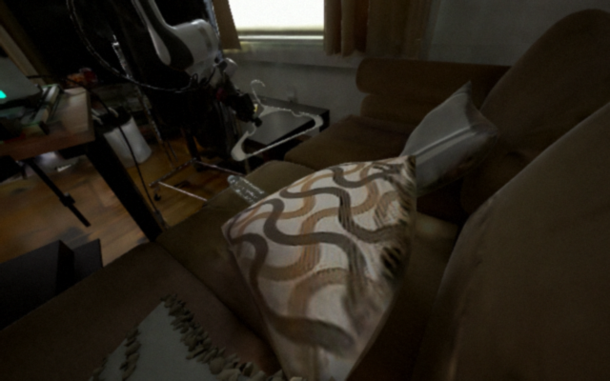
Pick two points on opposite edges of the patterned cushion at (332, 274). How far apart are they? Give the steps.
True span ≈ 23.7 cm
Edges: (254, 307), (413, 242)
Apparent span = √((413 - 254)² + (307 - 242)²) = 172 px
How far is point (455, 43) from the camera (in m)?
1.231
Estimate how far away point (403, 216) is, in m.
0.335
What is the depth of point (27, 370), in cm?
41.6
